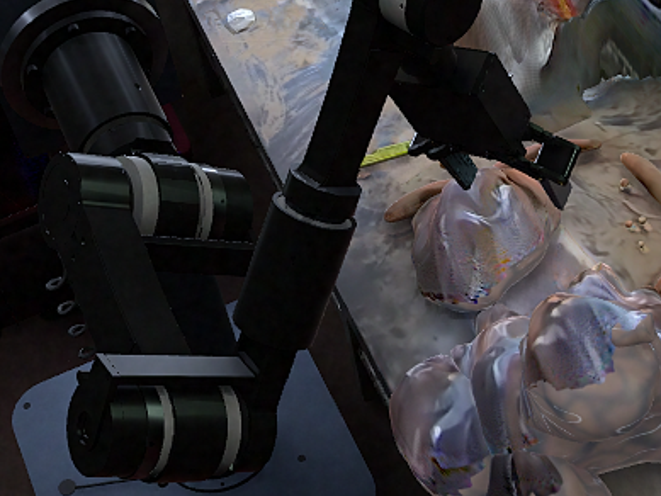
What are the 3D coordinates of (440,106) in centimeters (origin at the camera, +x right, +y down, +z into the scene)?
(8.9, -11.4, 121.6)

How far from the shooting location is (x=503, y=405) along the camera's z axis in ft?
5.443

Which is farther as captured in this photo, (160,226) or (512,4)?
(512,4)

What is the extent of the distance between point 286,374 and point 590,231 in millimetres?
843

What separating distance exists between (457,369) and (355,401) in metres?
0.968

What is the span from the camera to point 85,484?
236.2cm

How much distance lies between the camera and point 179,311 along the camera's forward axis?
199.1 centimetres

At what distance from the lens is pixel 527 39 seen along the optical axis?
82.27 inches

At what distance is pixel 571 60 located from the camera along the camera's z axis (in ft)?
6.676

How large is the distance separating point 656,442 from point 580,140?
49.8 cm

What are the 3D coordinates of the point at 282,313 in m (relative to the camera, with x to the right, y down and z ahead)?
(-0.035, 0.049, 1.126)

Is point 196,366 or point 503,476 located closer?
point 196,366

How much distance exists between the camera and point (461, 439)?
1685 mm

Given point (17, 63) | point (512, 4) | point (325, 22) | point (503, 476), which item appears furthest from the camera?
point (325, 22)

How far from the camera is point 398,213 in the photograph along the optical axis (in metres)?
1.945

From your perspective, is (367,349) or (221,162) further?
(221,162)

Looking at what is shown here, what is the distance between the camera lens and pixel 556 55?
2.044 metres

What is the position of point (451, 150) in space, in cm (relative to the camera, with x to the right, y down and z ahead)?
(10.2, -8.3, 128.7)

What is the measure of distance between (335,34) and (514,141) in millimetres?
983

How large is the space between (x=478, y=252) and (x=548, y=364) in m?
0.298

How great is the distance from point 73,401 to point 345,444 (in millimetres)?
1254

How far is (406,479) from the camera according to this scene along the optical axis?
2615mm

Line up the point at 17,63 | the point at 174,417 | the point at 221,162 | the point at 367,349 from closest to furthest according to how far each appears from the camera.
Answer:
the point at 174,417 < the point at 17,63 < the point at 367,349 < the point at 221,162
